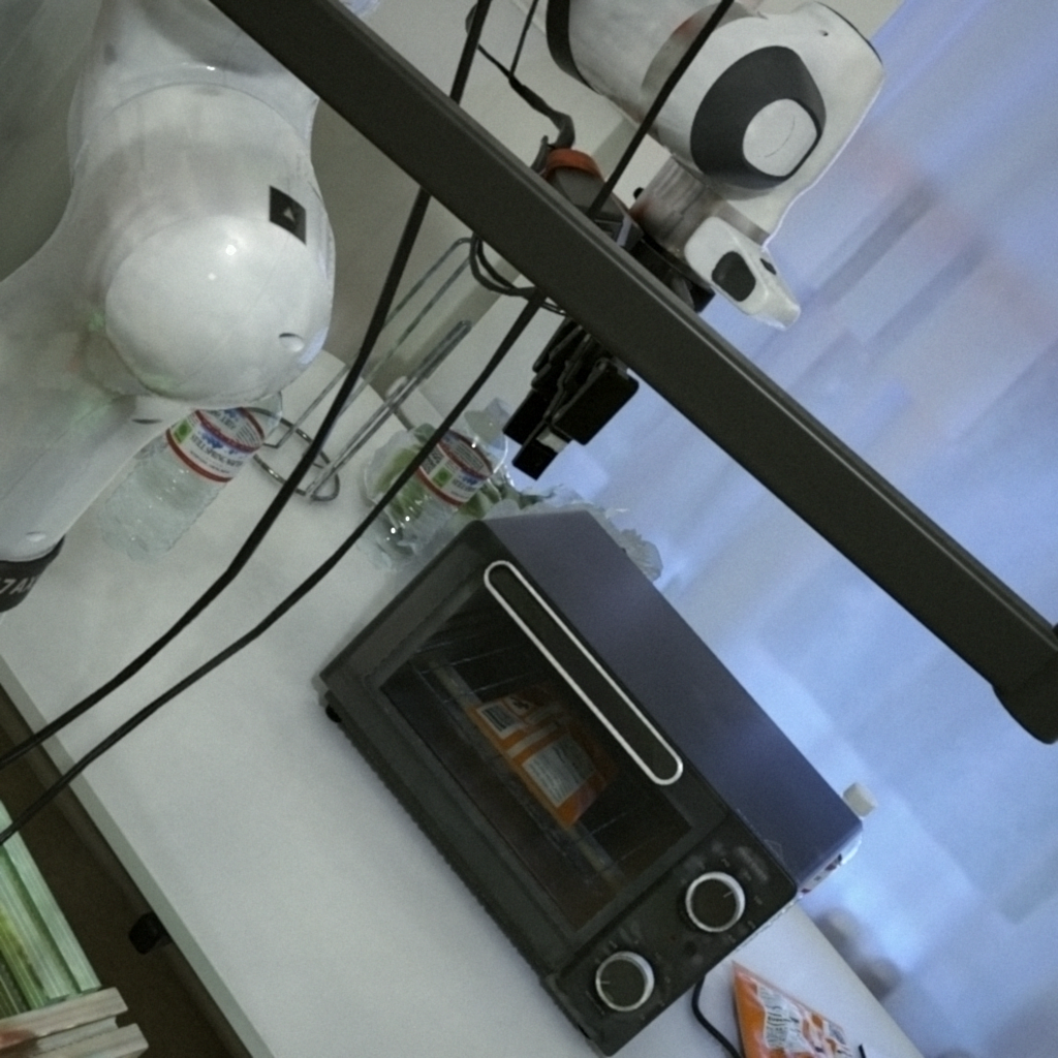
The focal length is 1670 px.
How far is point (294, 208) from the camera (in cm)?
68.8
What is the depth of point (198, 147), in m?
0.688
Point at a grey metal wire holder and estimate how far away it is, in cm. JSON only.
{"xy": [299, 491], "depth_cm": 153.9}
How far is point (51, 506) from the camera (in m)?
0.795
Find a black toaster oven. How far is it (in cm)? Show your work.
Location: (537, 781)
Edges: (416, 575), (738, 946)
Span in the image = √((738 - 416)² + (946 - 575)²) = 491 px
Real span ≈ 35.8 cm
Depth = focal length × real span / span in the image = 1670 × 35.8 / 491 = 121.8 cm
